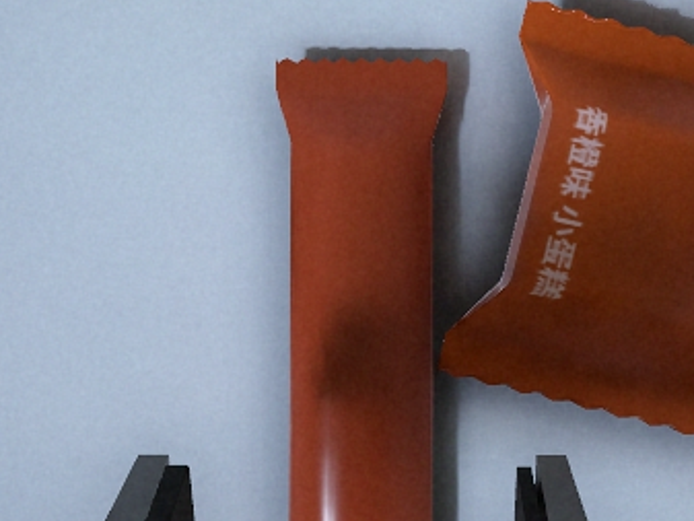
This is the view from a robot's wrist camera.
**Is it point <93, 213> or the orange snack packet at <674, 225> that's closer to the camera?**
The orange snack packet at <674, 225> is nearer.

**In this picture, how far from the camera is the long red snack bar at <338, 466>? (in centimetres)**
It's about 17.5 centimetres away.

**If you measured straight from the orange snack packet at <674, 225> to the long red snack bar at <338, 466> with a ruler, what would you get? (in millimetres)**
Roughly 68 millimetres.

